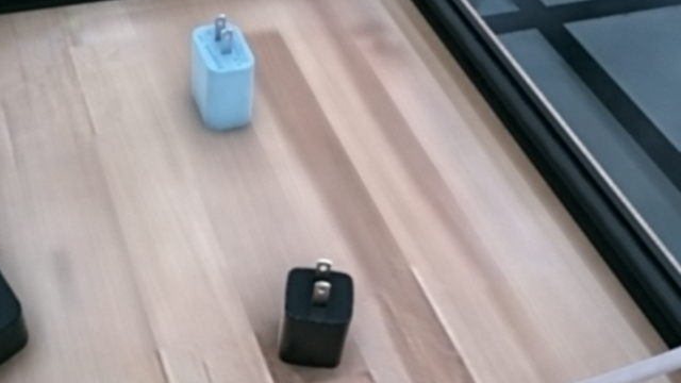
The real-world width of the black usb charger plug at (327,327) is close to 3 centimeters.
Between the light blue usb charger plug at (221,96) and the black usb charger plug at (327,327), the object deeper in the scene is the light blue usb charger plug.
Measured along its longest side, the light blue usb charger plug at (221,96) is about 6 centimeters.
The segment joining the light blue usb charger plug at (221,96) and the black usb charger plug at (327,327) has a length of 17 centimeters.
